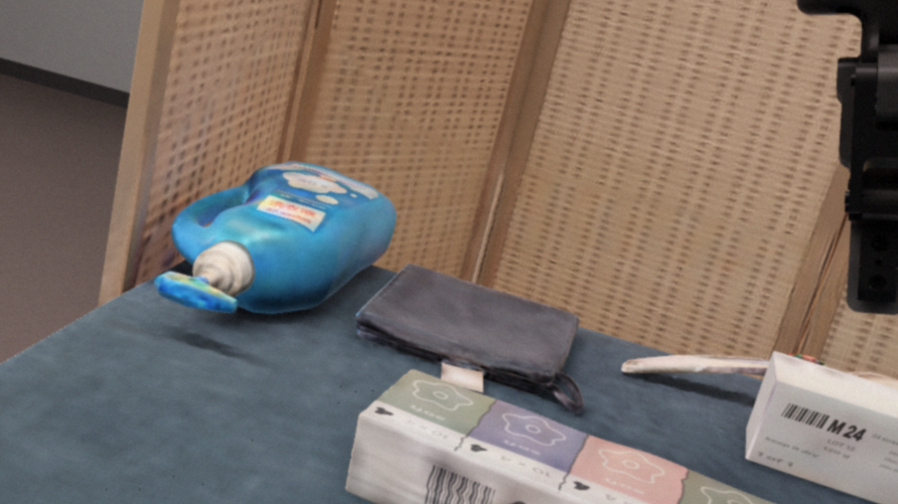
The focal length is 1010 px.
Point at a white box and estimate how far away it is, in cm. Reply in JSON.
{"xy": [826, 411], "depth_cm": 66.0}
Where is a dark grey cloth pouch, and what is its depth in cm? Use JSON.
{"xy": [465, 337], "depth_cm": 72.9}
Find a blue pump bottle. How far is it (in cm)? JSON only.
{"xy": [316, 212], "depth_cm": 75.3}
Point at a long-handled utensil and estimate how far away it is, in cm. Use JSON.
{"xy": [707, 363], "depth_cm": 77.3}
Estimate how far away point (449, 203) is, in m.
1.556
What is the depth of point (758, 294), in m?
1.474
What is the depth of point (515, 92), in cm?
157.0
